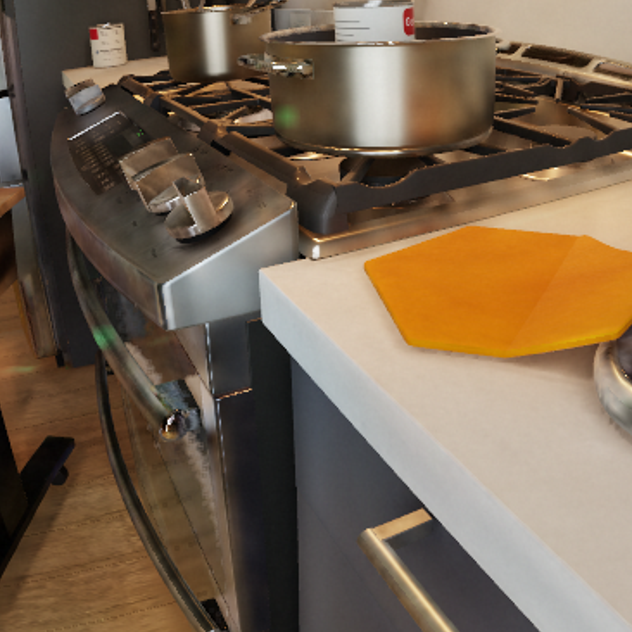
- How far away from the viewer does the orange trivet at pixel column 549, row 294 sit?
A) 38cm
B) 63cm
C) 23cm
D) 106cm
- A
- Is the spot at column 586, row 427 or the spot at column 123, row 555 the nearer one?
A) the spot at column 123, row 555
B) the spot at column 586, row 427
- B
- depth of the steel pot at pixel column 455, row 87
A) 107cm
B) 50cm
- B
- The oven door at pixel column 213, row 446 — depth?
A) 53cm
B) 27cm
- A
- Is the camera closer to the range knob at pixel column 214, row 209 than to the spot at column 61, row 363?
A) No
B) Yes
- B
